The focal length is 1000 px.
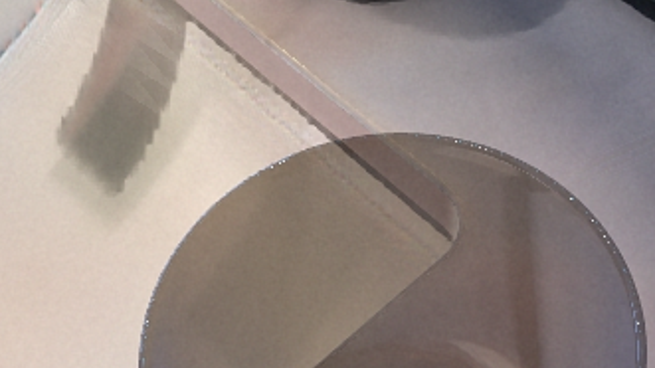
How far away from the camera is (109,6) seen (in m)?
0.413

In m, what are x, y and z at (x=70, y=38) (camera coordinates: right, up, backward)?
(-0.105, 0.060, -0.432)

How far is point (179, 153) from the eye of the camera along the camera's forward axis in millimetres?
394

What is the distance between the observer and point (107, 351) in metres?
0.386

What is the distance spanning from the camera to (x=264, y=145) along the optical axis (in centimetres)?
36.4

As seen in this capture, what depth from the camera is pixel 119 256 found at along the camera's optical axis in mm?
400

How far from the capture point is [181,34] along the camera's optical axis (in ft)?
1.262

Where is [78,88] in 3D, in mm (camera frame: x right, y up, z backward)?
(-102, 39, -428)

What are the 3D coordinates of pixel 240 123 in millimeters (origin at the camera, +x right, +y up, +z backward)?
(-31, 22, -371)

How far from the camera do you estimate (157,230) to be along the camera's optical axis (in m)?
0.396

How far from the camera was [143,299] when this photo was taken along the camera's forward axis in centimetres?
38.9

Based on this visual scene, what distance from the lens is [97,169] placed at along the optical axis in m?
0.416
